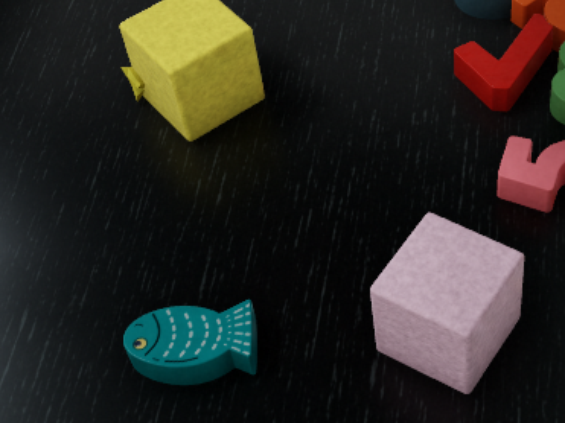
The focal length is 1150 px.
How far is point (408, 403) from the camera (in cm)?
34.8
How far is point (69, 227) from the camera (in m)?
0.392
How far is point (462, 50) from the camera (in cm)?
42.1
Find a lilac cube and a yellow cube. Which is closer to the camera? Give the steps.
Lilac cube: at (442, 282), depth ≈ 33.2 cm
Yellow cube: at (186, 41), depth ≈ 39.4 cm
Comparison: 33.2 < 39.4
Answer: lilac cube
